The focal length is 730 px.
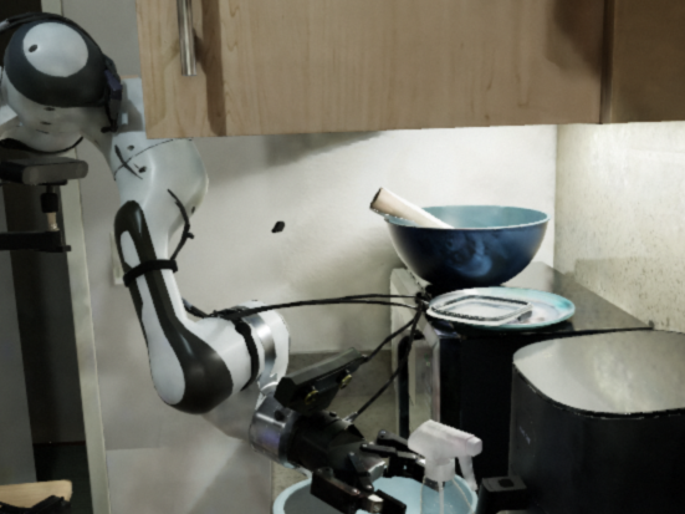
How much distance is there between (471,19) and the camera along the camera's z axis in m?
0.635

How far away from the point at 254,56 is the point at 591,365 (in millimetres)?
550

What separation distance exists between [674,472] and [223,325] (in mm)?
510

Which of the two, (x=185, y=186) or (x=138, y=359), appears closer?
(x=185, y=186)

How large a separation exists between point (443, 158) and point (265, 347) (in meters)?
0.768

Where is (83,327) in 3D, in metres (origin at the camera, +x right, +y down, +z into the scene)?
(-0.534, 0.146, 1.508)

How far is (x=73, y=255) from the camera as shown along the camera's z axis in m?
1.478

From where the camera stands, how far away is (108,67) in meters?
0.844

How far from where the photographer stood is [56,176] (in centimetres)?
115.5

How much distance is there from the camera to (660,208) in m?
1.115

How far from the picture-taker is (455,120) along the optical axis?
65.1 centimetres

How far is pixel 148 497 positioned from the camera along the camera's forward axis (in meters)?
1.601

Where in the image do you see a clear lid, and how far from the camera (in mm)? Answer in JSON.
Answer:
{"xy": [461, 308], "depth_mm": 1164}

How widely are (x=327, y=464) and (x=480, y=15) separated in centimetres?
49.7

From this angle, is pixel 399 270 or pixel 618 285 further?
pixel 399 270

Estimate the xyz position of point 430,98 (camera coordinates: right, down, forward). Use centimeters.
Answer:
(7.8, -13.9, 64.6)

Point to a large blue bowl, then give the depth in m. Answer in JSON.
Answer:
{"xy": [506, 242], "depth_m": 1.216}

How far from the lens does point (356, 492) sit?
76.8 cm

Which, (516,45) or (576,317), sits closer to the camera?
(516,45)
